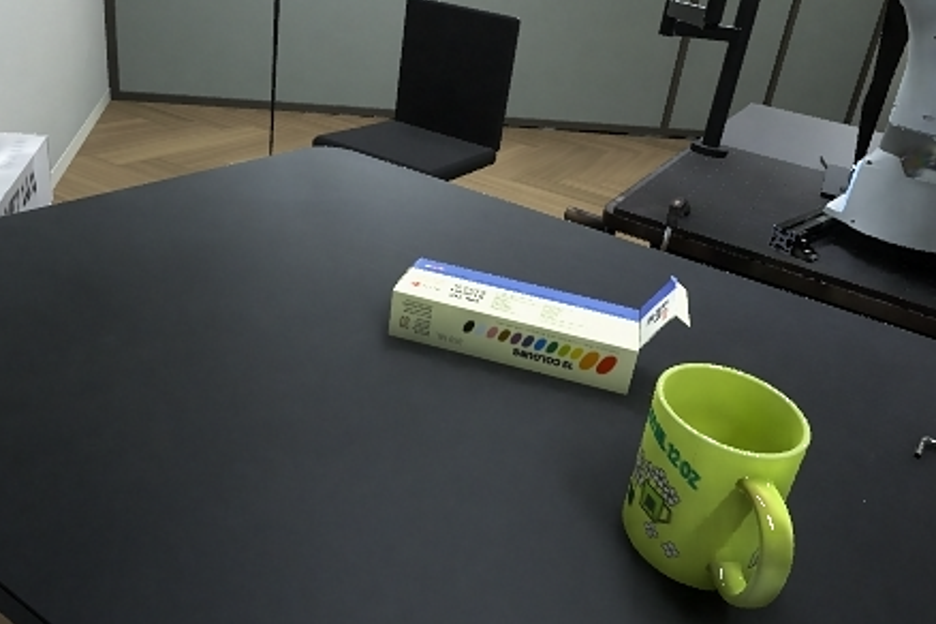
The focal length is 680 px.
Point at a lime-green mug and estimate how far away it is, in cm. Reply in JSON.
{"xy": [721, 473], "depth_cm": 35.4}
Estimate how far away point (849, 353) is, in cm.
68.2
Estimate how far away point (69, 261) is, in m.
0.604
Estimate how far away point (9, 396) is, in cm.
43.7
